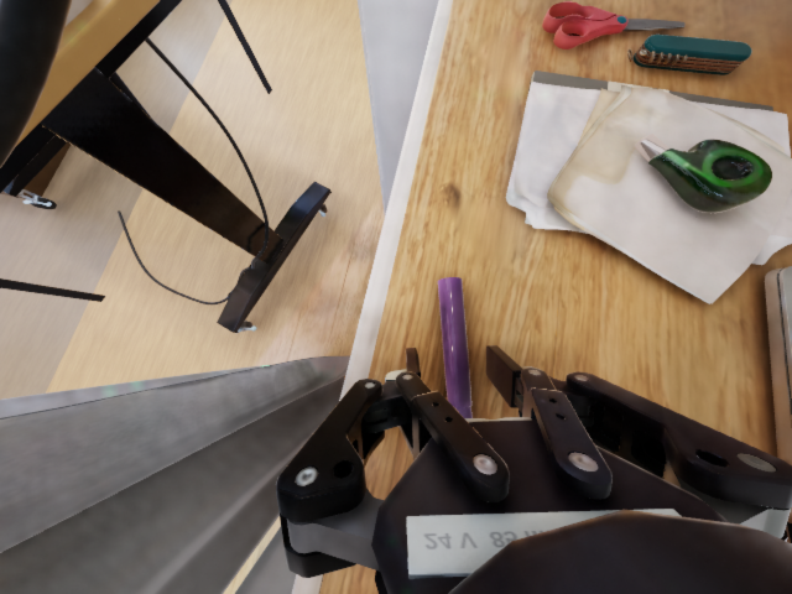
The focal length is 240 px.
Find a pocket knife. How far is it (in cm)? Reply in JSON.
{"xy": [650, 56], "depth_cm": 22.3}
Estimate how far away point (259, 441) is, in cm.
34.8
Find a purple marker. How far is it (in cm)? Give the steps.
Location: (453, 321)
Edges: (449, 277), (460, 408)
Size in pixels = sqrt((460 - 449)^2 + (408 - 277)^2) = 131 px
Actual size ≈ 9.2 cm
Depth = focal length * actual size / size in pixels = 240 * 9.2 / 131 = 16.9 cm
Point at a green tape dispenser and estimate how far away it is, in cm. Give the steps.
Location: (715, 170)
Edges: (699, 211), (705, 139)
Size in pixels = sqrt((705 - 699)^2 + (211 - 139)^2) = 72 px
Actual size ≈ 5.6 cm
Depth = focal length * actual size / size in pixels = 240 * 5.6 / 72 = 18.7 cm
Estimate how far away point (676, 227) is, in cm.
19.0
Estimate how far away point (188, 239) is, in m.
1.019
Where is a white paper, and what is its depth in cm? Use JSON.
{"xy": [548, 121], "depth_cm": 21.4}
